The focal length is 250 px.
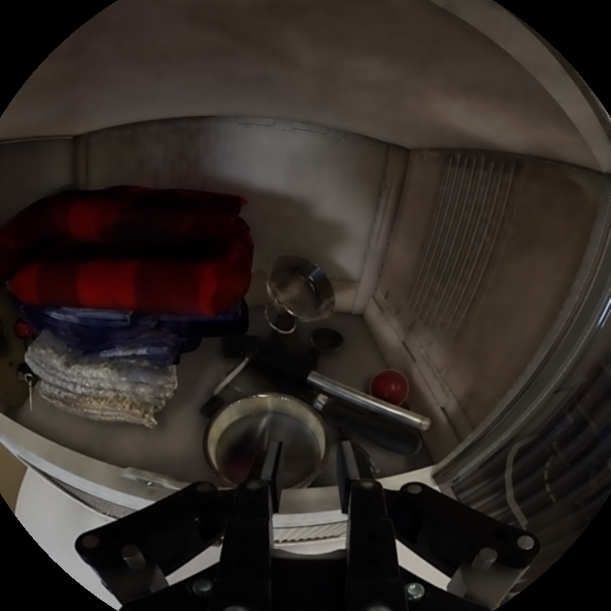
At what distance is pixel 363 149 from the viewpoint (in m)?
0.261

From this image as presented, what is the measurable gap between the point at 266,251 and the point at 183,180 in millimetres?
146

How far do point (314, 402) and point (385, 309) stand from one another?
173 millimetres

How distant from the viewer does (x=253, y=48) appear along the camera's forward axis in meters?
0.069

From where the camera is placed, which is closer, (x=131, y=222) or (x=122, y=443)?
(x=131, y=222)

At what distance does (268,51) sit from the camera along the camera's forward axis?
72 mm

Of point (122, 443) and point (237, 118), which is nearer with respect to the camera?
point (122, 443)

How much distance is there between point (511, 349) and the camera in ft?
0.417

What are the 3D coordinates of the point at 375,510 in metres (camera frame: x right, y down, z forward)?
(0.023, 0.067, 0.059)

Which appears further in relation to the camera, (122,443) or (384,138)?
(384,138)

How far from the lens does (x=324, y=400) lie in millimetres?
190

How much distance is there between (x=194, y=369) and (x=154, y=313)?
0.382 feet

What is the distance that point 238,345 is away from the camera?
0.884 ft

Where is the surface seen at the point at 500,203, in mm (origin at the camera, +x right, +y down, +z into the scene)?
(149, -78, 137)

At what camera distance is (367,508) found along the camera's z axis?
0.198 feet

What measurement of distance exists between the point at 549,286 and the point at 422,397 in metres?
0.159

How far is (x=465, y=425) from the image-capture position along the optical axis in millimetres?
156
